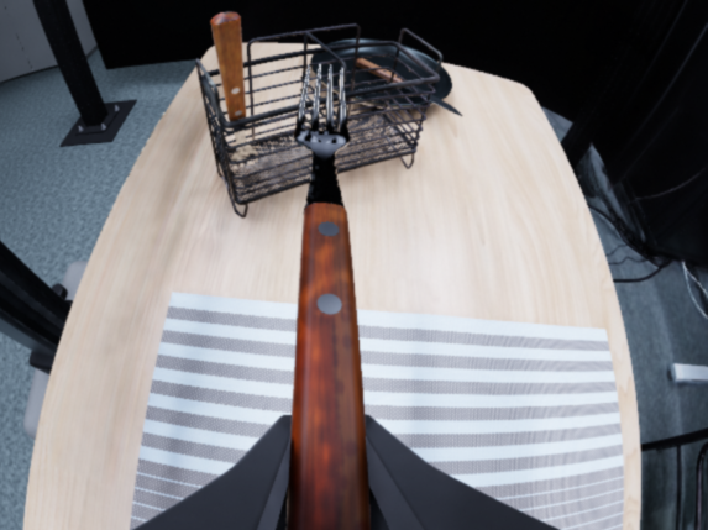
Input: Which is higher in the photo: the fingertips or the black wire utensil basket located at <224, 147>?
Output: the black wire utensil basket located at <224, 147>
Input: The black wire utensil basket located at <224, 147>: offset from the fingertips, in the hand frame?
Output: 73 mm to the left, 87 mm up and 220 mm forward
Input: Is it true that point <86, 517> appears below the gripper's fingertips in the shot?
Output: yes
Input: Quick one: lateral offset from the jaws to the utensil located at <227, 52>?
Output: 53 mm to the left
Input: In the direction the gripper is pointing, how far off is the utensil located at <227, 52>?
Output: about 142 mm
